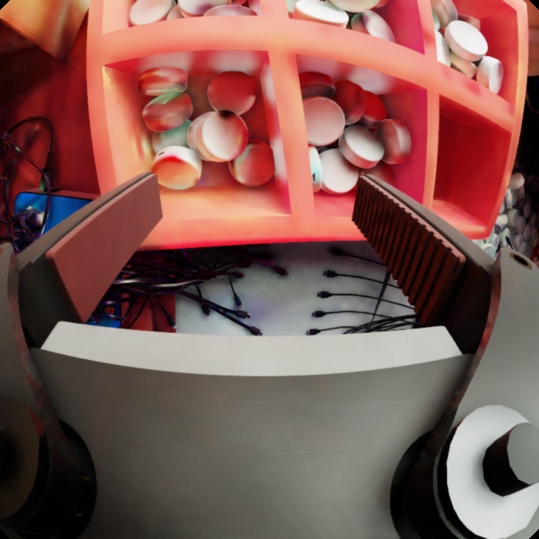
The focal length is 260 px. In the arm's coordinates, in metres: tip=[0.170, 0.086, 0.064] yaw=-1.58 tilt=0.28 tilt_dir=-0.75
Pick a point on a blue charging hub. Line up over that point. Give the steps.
Blue charging hub: pixel (116, 305)
Spot straight below the gripper: (230, 177)
Gap right in the image ≈ -0.148 m
Gap up in the image ≈ -0.138 m
Image right, in the arm's axes = (cos(yaw), sin(yaw)) = (cos(-1.58), sin(-1.58)) = (-0.009, -1.000)
Image up, in the arm's axes = (-sin(yaw), cos(yaw)) = (1.000, -0.009)
Move = gap right · image right + gap up · image up = -0.148 · (-0.009, -1.000) + (-0.138) · (1.000, -0.009) = (-0.137, 0.149) m
New position = tip + move = (0.170, 0.086) + (-0.137, 0.149) = (0.033, 0.235) m
Distance to move = √((-0.137)² + 0.149²) = 0.202 m
Lined up before the move (within 0.02 m)? 0.202 ≥ 0.02, so no
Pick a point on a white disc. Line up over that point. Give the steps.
White disc: pixel (398, 132)
Spot straight below the gripper: (230, 177)
Gap right in the image ≈ 0.154 m
Gap up in the image ≈ 0.056 m
Image right, in the arm's axes = (cos(yaw), sin(yaw)) = (cos(-1.58), sin(-1.58)) = (-0.009, -1.000)
Image up, in the arm's axes = (-sin(yaw), cos(yaw)) = (1.000, -0.009)
Move = gap right · image right + gap up · image up = 0.154 · (-0.009, -1.000) + 0.056 · (1.000, -0.009) = (0.055, -0.155) m
New position = tip + move = (0.170, 0.086) + (0.055, -0.155) = (0.225, -0.069) m
Distance to move = √(0.055² + (-0.155)²) = 0.164 m
Lined up before the move (within 0.02 m)? 0.164 ≥ 0.02, so no
